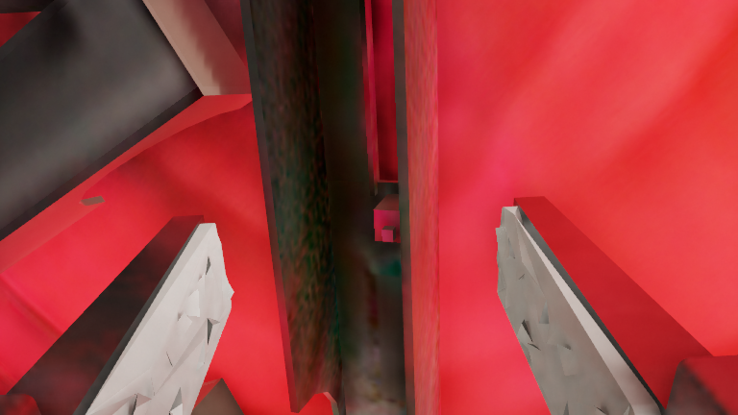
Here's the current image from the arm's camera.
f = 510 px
How far do I shift left or right to line up with point x=627, y=107? In centimetres, please. Answer in a sentence. Answer: Laterally, point x=627, y=107 lies away from the gripper tips by 4.4 cm right.
The gripper needs to line up with point x=347, y=414; what side-to-side move does that take? In centimetres, please. Answer in a sentence. Answer: The sideways correction needed to align the end effector with point x=347, y=414 is 0.4 cm left.
How far forward along the gripper's pointing direction does point x=701, y=269 sit relative to the gripper's fingertips? In centimetres, please. Answer in a sentence. Answer: Counting only the direction the gripper points, point x=701, y=269 is ahead of the jaw tips by 0.8 cm.
Does the hand's line of travel pass point x=701, y=269 at a distance of 4.2 cm or less? Reply YES or NO. Answer: NO
In the wrist camera image, does the gripper need to move up or down to point straight at point x=627, y=107? Answer in a sentence. Answer: In the gripper's camera frame, the direction toward point x=627, y=107 is up.
